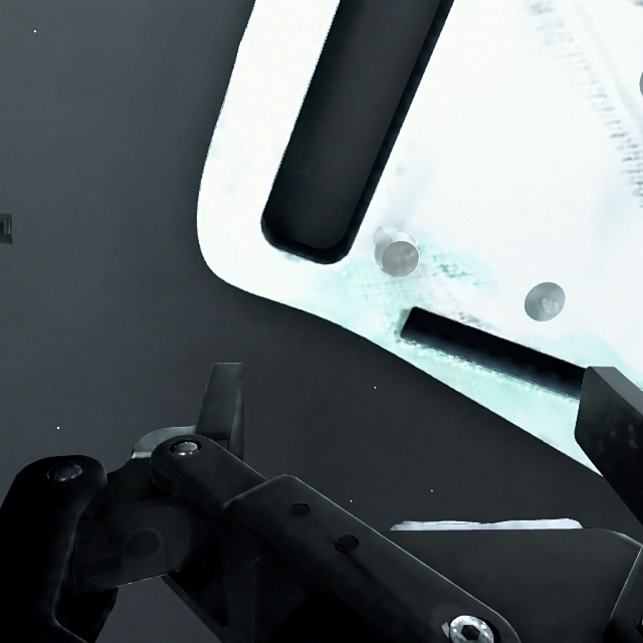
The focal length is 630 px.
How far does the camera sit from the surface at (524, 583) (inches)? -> I'd say 3.4 in.
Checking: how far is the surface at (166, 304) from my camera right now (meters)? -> Roughly 0.212 m from the viewpoint.
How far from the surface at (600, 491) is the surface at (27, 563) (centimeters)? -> Somewhere around 22.6 cm.
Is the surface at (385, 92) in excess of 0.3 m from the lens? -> no
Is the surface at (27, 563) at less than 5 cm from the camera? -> no
